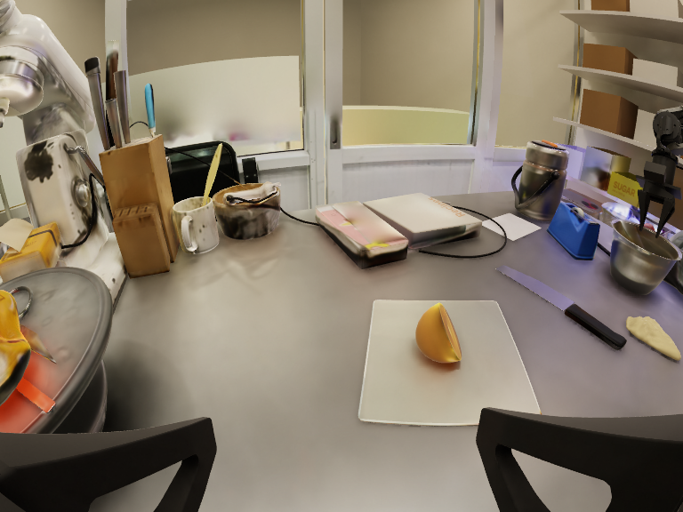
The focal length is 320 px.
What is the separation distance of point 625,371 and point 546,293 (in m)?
0.197

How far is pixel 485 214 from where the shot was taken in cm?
77.8

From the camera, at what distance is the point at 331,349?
15.15 inches

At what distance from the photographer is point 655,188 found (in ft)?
1.278

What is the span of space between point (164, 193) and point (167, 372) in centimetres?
34.8

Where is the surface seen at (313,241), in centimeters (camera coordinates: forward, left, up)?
(63.9, 5.6, 2.9)

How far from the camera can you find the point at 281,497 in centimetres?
22.1

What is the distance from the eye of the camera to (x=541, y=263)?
56.2cm

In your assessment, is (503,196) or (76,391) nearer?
(76,391)

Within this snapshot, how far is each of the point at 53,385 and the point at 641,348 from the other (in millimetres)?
713

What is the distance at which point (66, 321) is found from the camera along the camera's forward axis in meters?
0.225

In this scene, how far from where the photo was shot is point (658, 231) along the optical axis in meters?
0.396

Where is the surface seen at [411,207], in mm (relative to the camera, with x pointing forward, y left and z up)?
(695, -154, 107)

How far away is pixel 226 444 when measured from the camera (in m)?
0.263

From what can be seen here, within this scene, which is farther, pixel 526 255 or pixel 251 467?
pixel 526 255

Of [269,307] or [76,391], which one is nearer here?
[76,391]

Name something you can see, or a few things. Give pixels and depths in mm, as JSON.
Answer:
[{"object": "blue tape dispenser", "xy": [566, 226], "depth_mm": 614}, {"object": "wooden knife block", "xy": [131, 182], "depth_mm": 466}, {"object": "beige cloth", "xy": [648, 324], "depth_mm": 350}, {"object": "metal container", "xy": [651, 255], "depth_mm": 389}]

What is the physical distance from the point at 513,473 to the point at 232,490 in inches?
10.10
